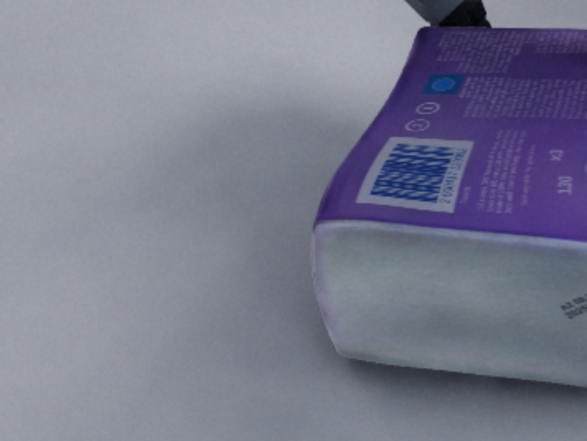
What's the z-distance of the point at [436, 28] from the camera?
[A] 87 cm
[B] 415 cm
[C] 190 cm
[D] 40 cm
D
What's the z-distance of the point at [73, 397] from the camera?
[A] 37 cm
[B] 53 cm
A
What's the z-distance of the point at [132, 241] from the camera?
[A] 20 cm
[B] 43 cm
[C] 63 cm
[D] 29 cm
B
